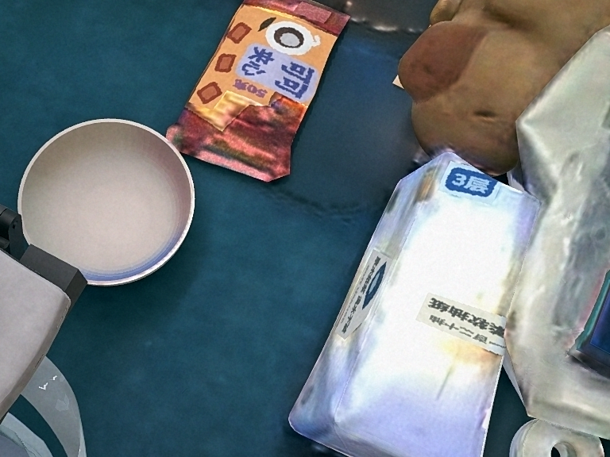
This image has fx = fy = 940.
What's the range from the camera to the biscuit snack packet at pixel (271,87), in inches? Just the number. 28.5
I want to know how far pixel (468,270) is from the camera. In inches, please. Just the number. 25.5
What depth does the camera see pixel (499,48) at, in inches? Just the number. 26.0
